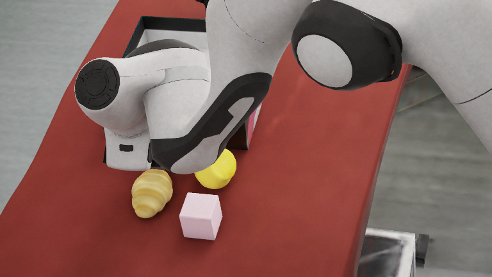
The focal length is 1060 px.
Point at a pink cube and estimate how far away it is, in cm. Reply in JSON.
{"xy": [198, 212], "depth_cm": 159.6}
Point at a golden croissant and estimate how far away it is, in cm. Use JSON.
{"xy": [146, 204], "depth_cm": 165.6}
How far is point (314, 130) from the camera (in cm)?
176.5
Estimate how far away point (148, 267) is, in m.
1.594
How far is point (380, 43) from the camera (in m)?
1.070
